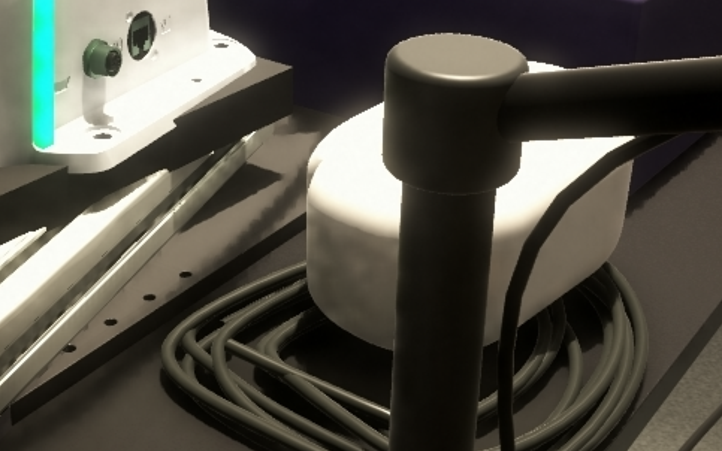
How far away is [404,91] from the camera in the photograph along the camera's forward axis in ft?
0.915

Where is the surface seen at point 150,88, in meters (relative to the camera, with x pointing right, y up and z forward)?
(-0.101, 0.066, 0.628)

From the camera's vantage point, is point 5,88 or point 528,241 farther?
point 5,88

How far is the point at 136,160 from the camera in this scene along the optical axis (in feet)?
1.961

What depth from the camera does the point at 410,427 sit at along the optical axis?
12.64 inches

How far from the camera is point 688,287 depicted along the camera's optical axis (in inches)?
24.82

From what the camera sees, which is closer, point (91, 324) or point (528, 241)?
point (528, 241)

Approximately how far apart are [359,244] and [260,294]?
0.105m

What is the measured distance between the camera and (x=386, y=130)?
290 mm

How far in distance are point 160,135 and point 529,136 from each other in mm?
350

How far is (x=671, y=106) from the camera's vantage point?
10.06 inches

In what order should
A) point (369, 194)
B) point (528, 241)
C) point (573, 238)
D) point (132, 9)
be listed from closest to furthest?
point (528, 241) < point (369, 194) < point (573, 238) < point (132, 9)

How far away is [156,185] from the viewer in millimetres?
608

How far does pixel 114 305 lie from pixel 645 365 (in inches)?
9.15

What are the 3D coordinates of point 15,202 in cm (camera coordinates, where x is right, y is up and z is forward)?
(-14.2, 1.0, 54.3)

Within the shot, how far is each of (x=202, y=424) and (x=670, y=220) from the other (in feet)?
0.980

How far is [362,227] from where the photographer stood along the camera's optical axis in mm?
519
